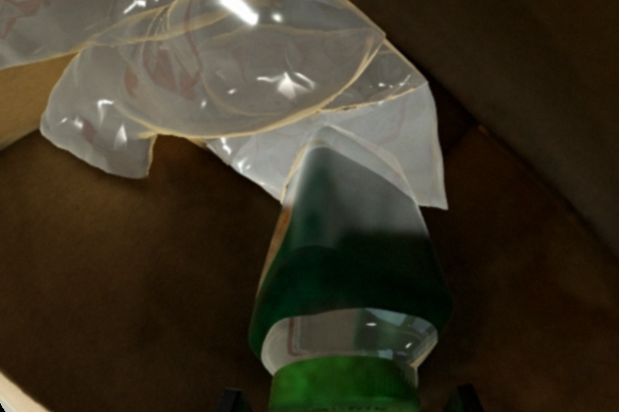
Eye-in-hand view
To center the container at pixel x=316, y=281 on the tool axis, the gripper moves 11 mm left and 48 mm up.
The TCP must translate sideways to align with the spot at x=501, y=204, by 100 mm right.
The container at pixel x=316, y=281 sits 50 mm from the gripper's fingertips.
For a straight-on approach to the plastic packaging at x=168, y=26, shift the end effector 57 mm left and 132 mm up.
